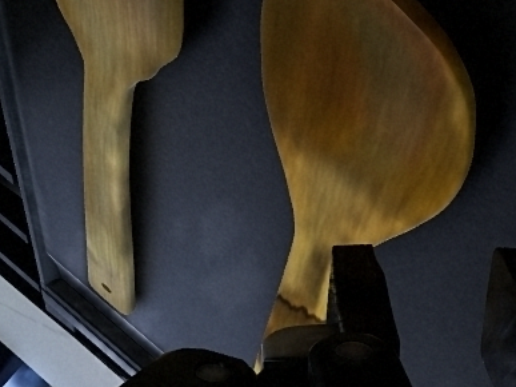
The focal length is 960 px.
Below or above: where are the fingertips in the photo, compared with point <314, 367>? above
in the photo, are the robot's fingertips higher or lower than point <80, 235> lower
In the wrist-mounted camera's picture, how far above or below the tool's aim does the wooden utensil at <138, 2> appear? up: 3.5 cm
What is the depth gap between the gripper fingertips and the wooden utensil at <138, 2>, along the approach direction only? roughly 10.8 cm
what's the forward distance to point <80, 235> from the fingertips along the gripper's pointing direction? roughly 26.6 cm
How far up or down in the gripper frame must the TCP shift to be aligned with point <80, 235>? down: 9.5 cm
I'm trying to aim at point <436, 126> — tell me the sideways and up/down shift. right: 1.0 cm, up: 1.6 cm
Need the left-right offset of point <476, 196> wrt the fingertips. right: 2.4 cm
